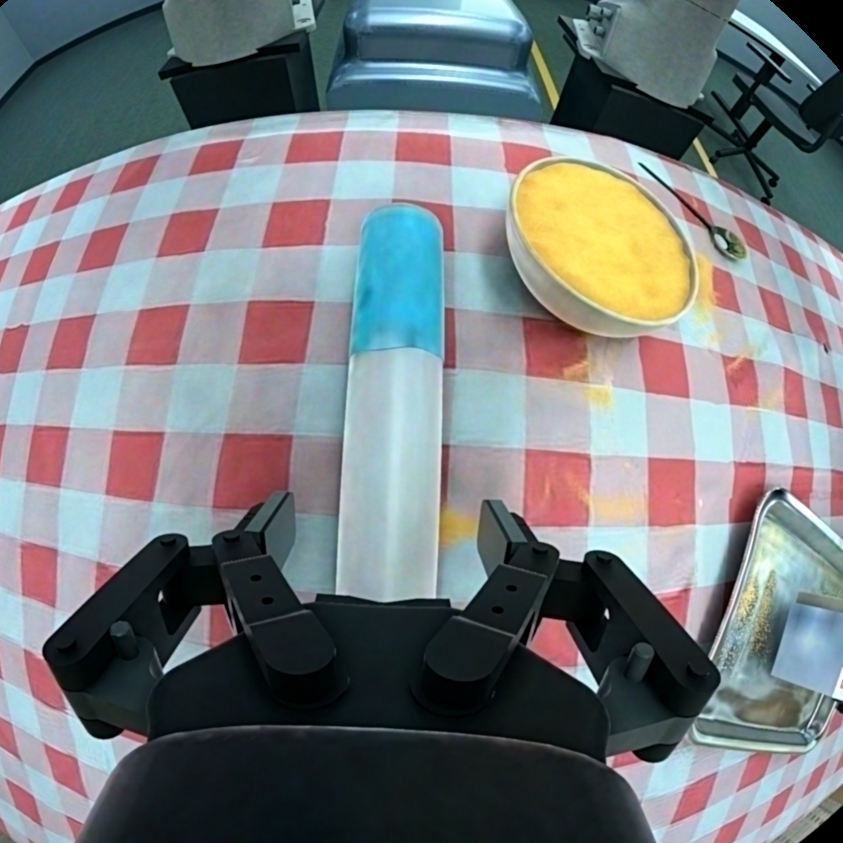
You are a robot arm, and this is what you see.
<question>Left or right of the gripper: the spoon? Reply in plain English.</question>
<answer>Right, as far as I can tell.</answer>
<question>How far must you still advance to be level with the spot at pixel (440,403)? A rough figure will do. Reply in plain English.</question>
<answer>0.03 m from the fingertips.</answer>
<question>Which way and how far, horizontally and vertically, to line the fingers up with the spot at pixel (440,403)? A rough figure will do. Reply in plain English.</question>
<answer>I'd say 0.02 m right and 0.04 m up.</answer>
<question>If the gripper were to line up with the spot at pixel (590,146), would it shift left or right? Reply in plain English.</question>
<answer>Right, judging by the image.</answer>
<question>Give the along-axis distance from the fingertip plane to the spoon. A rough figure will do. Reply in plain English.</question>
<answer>Around 0.13 m to go.</answer>
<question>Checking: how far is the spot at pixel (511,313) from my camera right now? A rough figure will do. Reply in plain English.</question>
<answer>The depth is 0.22 m.</answer>
